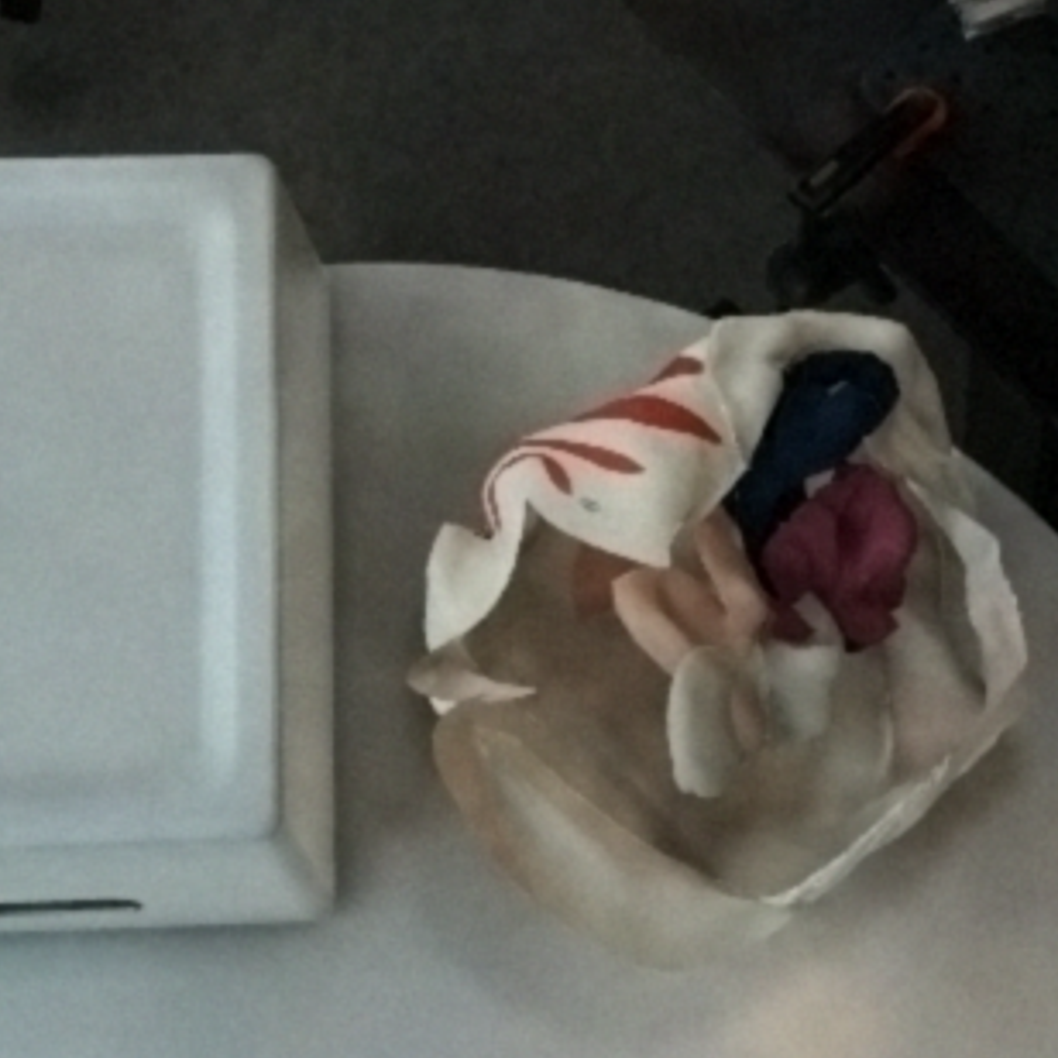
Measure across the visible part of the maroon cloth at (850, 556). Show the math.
Actual size ≈ 7.0 cm
Edges: (766, 542), (906, 566)
Size in pixels = √((906 − 766)² + (566 − 542)²) = 142 px
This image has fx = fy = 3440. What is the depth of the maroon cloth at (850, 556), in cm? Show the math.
Distance from the camera = focal length × actual size ÷ size in pixels = 3440 × 7.0 ÷ 142 = 169.6 cm
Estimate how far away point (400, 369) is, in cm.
187.5
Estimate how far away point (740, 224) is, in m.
2.701
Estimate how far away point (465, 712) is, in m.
1.633
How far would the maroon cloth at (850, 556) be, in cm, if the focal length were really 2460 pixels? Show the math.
Distance from the camera = focal length × actual size ÷ size in pixels = 2460 × 7.0 ÷ 142 = 121.3 cm
